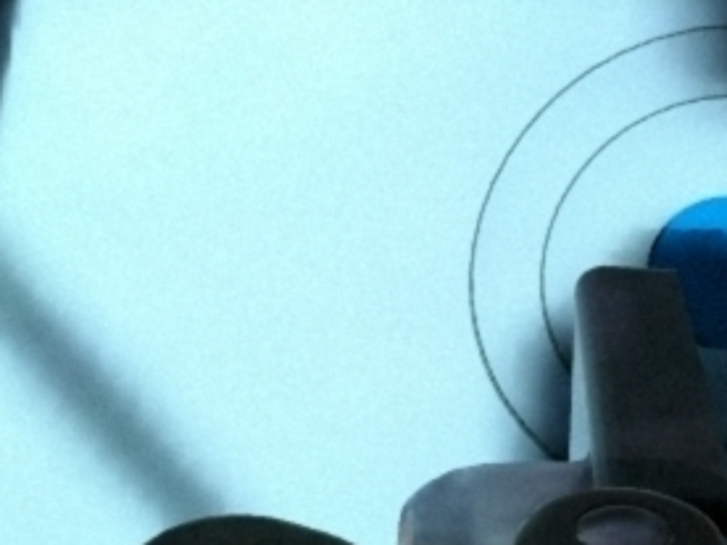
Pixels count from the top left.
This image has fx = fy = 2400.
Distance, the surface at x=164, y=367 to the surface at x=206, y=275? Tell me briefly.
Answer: roughly 1.2 cm
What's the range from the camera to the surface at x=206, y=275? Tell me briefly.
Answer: The camera is 26.9 cm from the surface at x=206, y=275.
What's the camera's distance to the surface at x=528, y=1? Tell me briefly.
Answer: Its depth is about 26.1 cm.
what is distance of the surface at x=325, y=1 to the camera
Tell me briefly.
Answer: Roughly 25.9 cm from the viewpoint.
